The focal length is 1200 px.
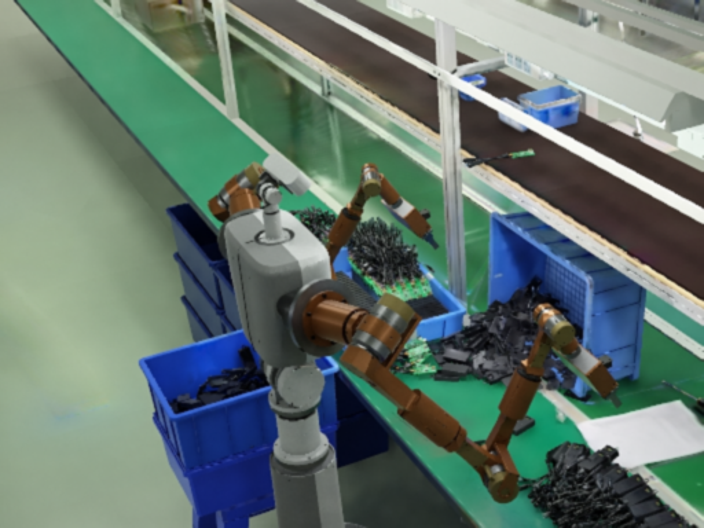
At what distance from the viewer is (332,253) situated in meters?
3.32

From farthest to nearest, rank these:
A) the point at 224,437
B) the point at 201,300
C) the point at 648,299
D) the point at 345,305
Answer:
the point at 201,300 → the point at 648,299 → the point at 224,437 → the point at 345,305

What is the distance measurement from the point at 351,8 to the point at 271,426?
1957mm

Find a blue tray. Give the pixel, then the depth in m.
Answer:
(450,323), 3.378 m

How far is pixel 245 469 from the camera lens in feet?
10.82

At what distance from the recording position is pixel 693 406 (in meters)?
3.02

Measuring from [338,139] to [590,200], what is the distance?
2.09m

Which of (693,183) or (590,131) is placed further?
(590,131)

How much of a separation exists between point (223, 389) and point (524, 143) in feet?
3.58

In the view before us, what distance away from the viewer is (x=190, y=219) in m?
4.83

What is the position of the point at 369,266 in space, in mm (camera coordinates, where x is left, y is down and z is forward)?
(-52, 6, 3625)

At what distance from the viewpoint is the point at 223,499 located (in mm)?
3313

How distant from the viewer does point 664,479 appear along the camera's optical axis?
2770 millimetres

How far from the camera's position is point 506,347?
10.694 ft

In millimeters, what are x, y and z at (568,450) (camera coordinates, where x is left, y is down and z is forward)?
(-502, 432, 2786)

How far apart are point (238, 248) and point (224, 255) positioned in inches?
10.54

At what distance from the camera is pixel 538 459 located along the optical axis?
2.87 meters

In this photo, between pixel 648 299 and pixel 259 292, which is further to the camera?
pixel 648 299
